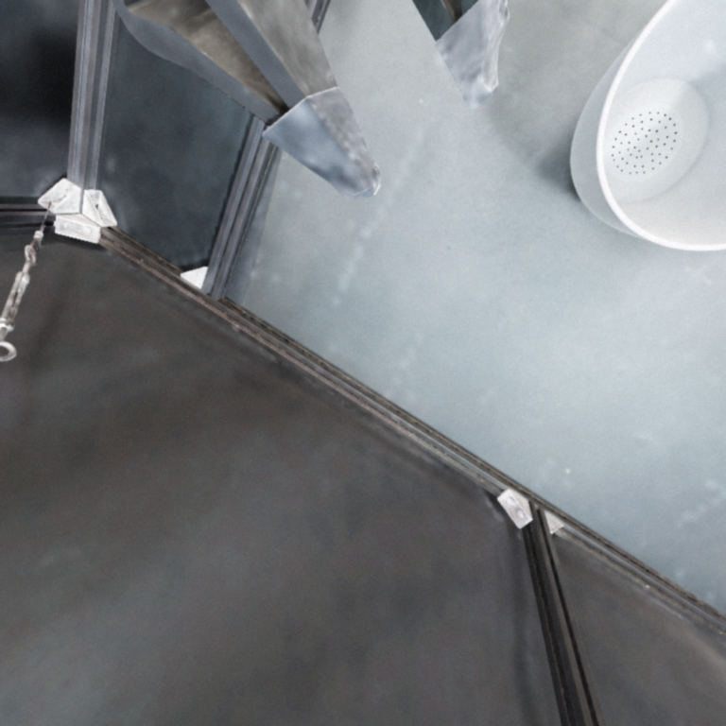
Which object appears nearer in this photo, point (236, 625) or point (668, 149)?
point (236, 625)

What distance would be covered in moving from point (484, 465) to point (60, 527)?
0.366 metres

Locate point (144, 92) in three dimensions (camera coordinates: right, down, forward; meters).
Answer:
(-0.204, -0.253, 0.319)

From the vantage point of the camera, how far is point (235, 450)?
0.270 metres

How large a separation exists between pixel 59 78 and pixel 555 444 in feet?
2.054

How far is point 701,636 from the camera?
40.6 centimetres

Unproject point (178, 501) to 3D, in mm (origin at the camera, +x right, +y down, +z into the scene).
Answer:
(-119, 89, 220)

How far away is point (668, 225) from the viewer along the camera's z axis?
0.228m

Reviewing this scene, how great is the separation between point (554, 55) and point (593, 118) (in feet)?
0.361

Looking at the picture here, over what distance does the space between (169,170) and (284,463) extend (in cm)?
31.2

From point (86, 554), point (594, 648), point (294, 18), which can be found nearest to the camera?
point (294, 18)

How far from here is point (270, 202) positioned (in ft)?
1.089

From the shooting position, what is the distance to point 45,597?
159mm

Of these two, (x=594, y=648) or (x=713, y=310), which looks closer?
(x=713, y=310)

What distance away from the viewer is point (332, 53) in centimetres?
27.2

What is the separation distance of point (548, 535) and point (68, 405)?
1.429 ft

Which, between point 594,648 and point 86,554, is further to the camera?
point 594,648

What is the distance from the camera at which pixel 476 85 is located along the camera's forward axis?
0.432ft

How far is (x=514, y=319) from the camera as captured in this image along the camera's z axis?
0.322 metres

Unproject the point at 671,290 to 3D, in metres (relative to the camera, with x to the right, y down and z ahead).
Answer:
(0.255, -0.060, 0.283)

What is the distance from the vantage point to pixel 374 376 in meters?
0.383

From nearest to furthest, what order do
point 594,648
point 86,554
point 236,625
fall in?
1. point 86,554
2. point 236,625
3. point 594,648

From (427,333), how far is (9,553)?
32.2cm
